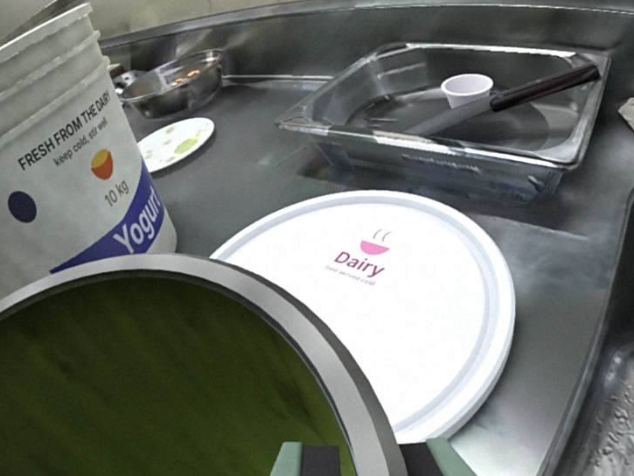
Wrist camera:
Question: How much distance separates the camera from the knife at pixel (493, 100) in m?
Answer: roughly 0.44 m

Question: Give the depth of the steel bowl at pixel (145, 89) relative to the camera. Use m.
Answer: roughly 0.87 m

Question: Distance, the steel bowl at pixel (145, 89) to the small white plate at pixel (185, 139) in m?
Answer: roughly 0.27 m

